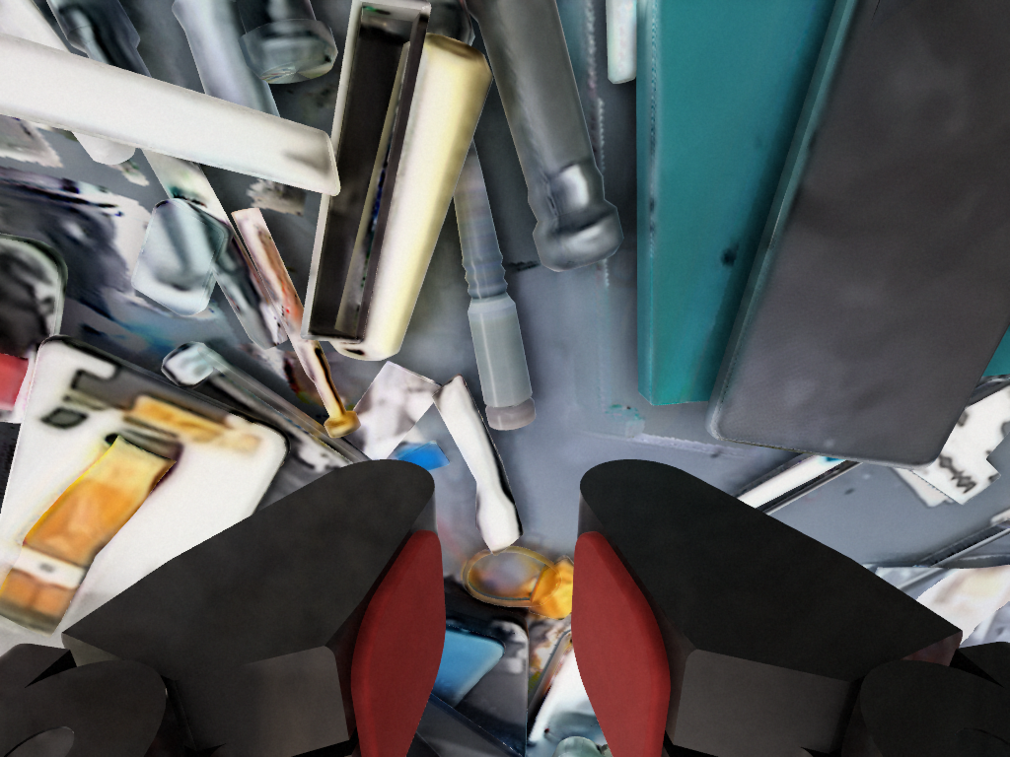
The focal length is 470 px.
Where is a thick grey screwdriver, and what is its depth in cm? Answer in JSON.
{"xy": [578, 209], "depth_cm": 11.9}
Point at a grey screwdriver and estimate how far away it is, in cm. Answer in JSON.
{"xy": [504, 346], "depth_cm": 13.9}
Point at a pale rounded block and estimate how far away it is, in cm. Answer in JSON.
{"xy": [192, 240], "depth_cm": 12.6}
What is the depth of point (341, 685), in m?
0.06
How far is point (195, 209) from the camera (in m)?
0.12
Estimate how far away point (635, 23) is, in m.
0.12
